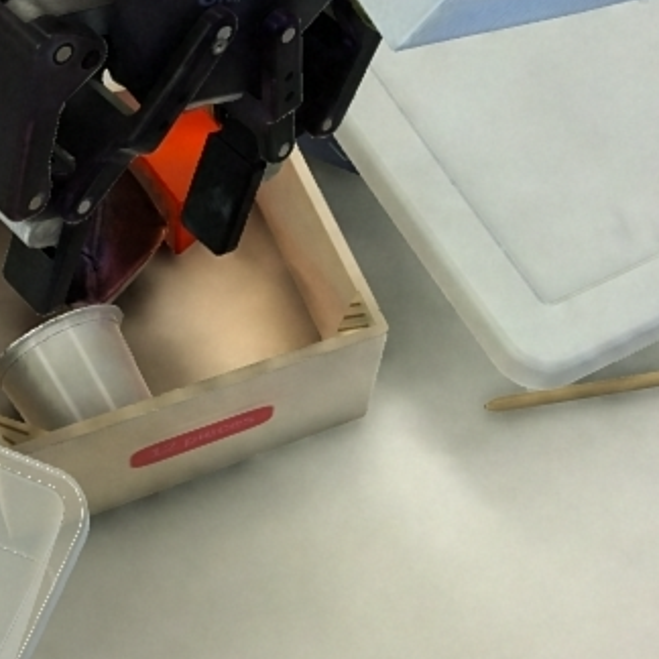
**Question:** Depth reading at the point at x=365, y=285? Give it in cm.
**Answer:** 48.4

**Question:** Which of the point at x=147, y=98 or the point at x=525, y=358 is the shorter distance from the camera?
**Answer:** point at x=147, y=98

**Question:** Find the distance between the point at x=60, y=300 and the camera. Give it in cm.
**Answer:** 41.5

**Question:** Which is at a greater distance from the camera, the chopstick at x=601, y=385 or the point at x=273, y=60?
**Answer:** chopstick at x=601, y=385

